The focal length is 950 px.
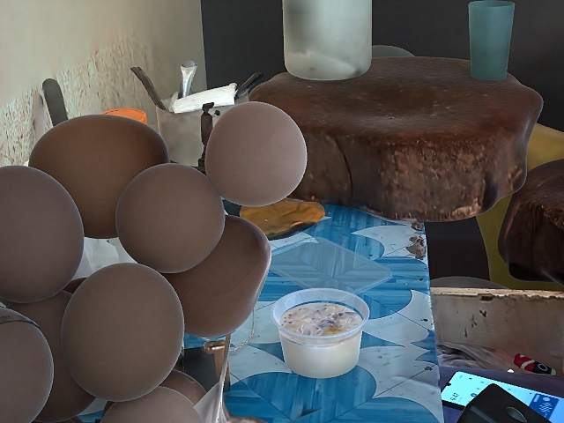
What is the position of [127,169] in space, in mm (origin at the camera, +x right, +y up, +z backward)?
(-133, 36, -810)

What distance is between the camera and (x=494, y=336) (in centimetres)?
134.0

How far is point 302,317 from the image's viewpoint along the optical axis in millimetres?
1108

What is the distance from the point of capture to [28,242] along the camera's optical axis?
739 millimetres

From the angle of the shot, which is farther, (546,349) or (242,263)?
(546,349)

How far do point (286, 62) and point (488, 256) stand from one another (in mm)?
748

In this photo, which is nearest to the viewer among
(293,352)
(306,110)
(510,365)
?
(293,352)

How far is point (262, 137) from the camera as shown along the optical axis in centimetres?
78.3

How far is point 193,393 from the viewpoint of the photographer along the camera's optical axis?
868 millimetres

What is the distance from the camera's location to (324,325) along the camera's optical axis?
108.5 centimetres

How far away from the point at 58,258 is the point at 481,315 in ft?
2.44

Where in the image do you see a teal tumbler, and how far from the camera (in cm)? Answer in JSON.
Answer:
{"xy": [489, 34], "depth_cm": 156.6}

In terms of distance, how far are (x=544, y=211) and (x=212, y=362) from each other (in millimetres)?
689

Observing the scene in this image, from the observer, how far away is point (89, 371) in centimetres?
74.1

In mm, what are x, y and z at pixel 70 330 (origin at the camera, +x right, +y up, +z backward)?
(-166, -94, -745)

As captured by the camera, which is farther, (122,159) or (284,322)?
(284,322)

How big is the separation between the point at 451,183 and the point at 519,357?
275 mm

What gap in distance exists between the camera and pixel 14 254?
29.05 inches
